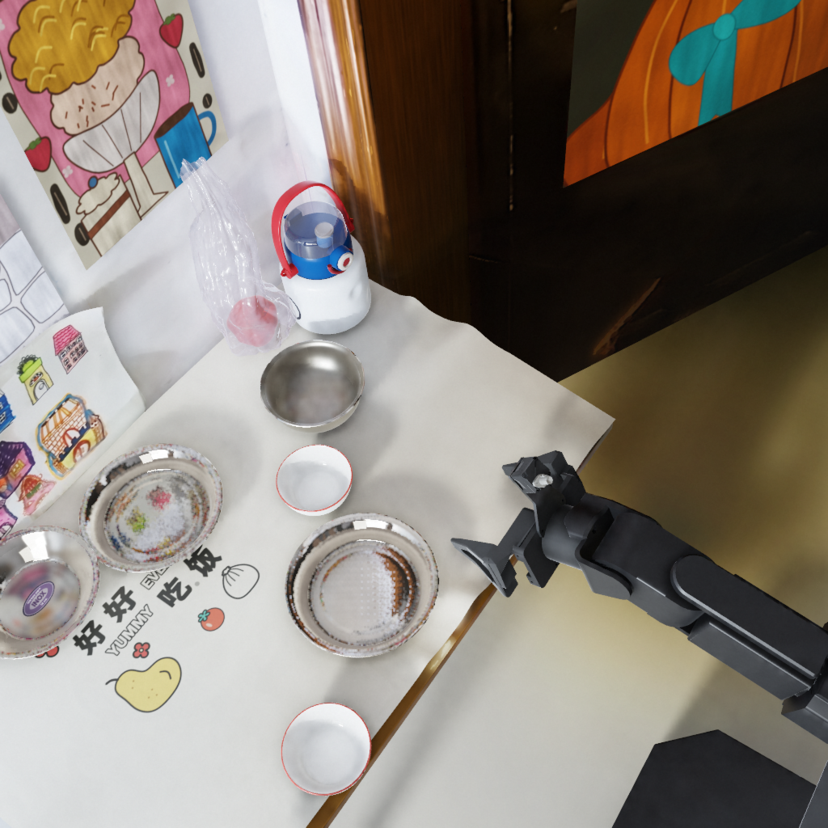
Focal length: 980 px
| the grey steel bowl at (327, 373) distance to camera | 118.2 centimeters. |
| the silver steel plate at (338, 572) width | 16.1 centimeters. |
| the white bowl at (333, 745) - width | 8.5 centimeters. |
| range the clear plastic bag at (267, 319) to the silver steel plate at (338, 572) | 30.5 centimeters. |
